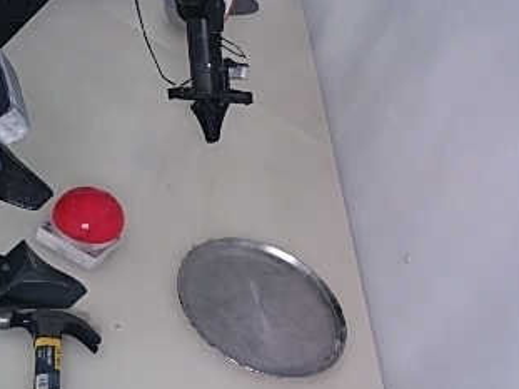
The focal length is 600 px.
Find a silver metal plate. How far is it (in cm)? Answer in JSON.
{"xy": [229, 291], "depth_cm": 85.2}
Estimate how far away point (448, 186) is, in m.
0.871
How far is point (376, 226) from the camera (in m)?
1.046
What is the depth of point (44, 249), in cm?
75.6
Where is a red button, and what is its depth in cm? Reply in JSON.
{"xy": [75, 224], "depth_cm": 73.4}
